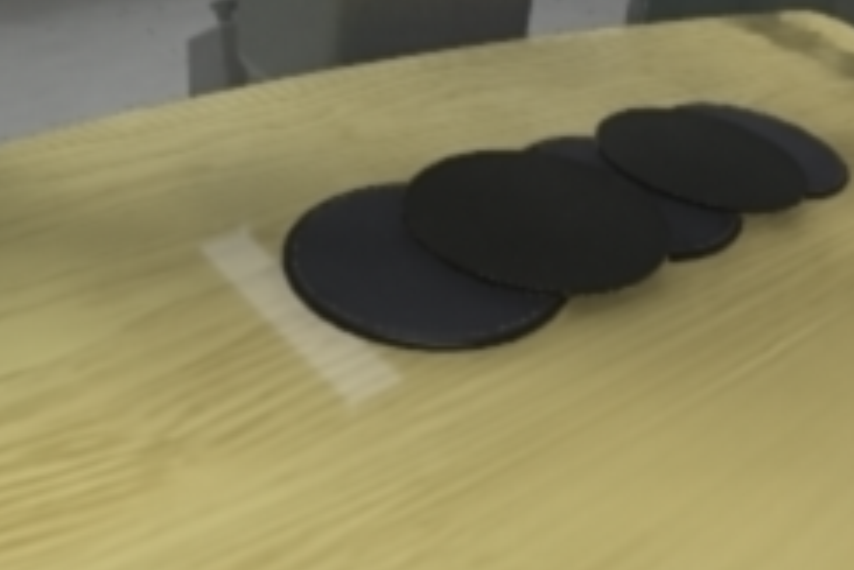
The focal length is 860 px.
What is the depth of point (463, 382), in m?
0.280
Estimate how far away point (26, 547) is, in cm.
20.3
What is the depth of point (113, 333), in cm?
27.7
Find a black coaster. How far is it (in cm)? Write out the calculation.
Pixel: (670, 145)
Endpoints: (595, 134), (808, 187)
Size in the image = sqrt((808 - 595)^2 + (187 - 134)^2) = 219 px
Real size: about 11.2 cm
Depth = focal length * real size / size in the image = 860 * 11.2 / 219 = 44.0 cm
